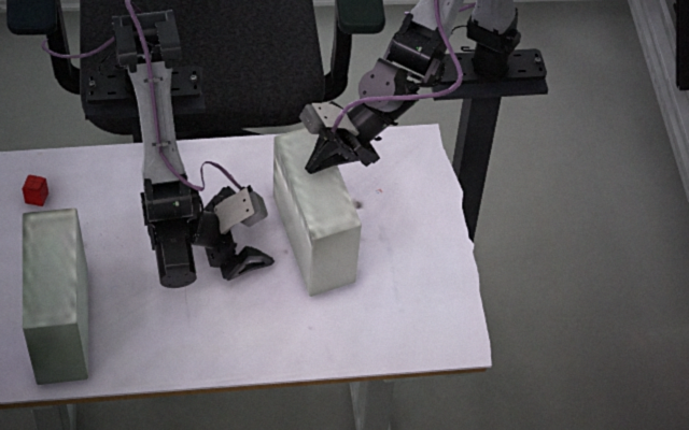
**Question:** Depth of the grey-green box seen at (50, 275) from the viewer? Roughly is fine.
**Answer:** 203cm

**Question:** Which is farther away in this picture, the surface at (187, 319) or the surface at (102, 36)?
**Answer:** the surface at (102, 36)

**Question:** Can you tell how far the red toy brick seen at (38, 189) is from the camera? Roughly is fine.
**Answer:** 227cm

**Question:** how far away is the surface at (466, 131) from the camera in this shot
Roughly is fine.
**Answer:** 263cm

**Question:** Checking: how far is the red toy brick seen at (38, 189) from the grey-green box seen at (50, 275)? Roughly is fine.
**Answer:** 29cm

